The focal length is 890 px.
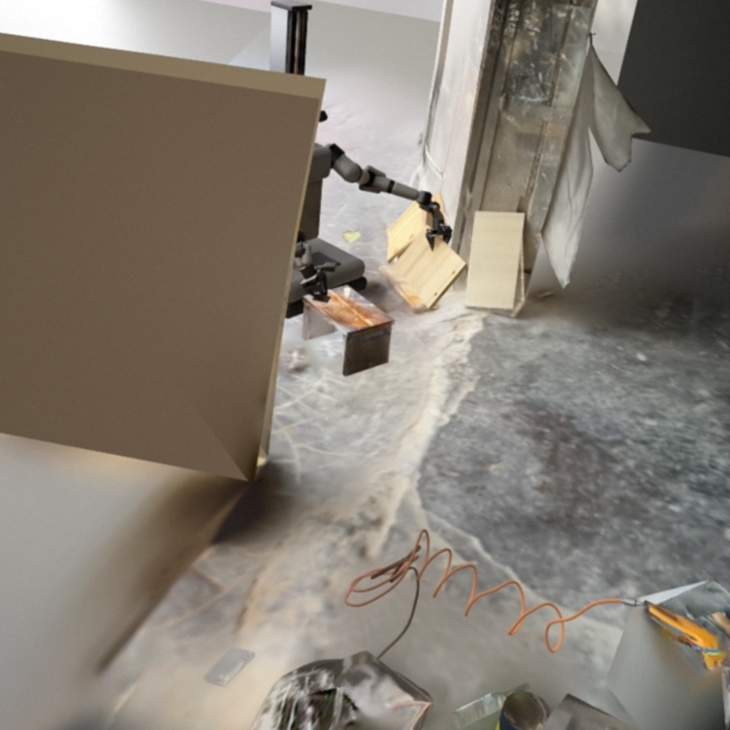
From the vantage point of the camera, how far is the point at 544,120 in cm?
364.6

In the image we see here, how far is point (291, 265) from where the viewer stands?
2.618 m

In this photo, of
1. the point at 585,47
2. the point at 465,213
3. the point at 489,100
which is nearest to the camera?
the point at 585,47

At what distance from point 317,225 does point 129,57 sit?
4.862ft

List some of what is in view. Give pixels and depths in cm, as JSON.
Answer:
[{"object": "small stained furniture", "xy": [375, 329], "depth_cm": 345.1}, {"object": "light yellow wooden furniture", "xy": [420, 258], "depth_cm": 417.9}, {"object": "orange coiled cord", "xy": [401, 566], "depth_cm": 250.4}, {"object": "white hanging cloth", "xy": [593, 95], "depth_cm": 356.1}, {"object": "pale beige leaning board", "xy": [491, 269], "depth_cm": 388.4}]

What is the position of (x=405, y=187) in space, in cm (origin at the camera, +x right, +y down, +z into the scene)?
(18.5, -80.5, 403.4)

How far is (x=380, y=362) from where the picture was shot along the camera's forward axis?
3.568m

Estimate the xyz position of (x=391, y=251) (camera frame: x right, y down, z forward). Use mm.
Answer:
(131, -568, 4446)

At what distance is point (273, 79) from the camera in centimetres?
241.4

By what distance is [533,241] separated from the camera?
3899 millimetres

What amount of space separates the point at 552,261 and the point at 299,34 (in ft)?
4.566

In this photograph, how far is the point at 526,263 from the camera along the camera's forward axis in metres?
3.952

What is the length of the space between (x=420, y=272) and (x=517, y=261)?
493 millimetres

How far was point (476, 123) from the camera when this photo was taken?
12.314 ft

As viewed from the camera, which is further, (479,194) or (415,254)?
(415,254)

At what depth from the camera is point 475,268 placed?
153.92 inches

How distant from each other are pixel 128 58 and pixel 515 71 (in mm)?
1743

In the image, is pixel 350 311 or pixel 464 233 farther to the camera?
pixel 464 233
